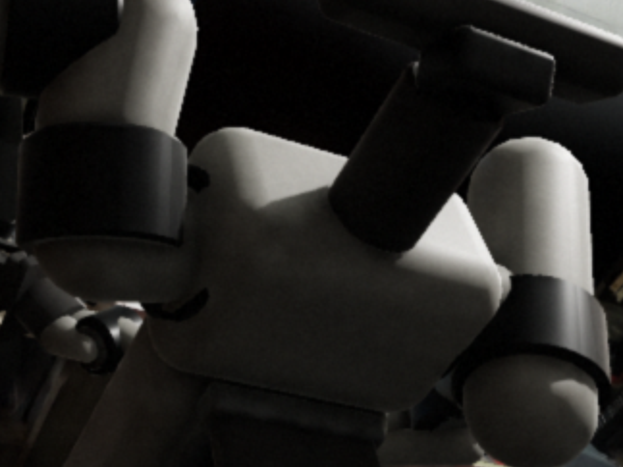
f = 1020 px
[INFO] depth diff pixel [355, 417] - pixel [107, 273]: 11.3 cm.
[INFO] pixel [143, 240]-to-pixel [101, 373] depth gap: 38.9 cm.
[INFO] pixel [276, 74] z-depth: 125.9 cm.
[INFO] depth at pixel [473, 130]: 54.2 cm.
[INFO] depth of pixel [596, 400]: 64.4 cm.
